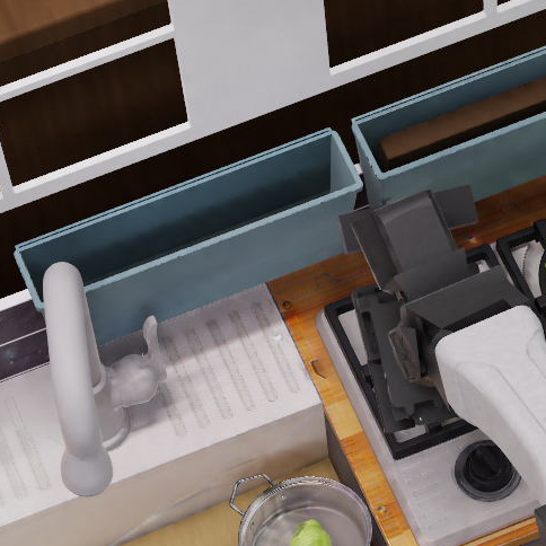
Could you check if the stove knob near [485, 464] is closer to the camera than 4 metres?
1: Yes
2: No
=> 1
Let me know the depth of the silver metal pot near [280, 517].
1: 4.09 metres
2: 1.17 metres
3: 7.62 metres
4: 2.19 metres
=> 4
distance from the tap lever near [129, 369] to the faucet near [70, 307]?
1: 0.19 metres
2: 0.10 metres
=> 1
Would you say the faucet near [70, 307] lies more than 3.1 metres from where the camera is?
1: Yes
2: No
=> 2
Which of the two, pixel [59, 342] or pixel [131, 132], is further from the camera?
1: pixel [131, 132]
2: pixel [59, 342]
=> 1
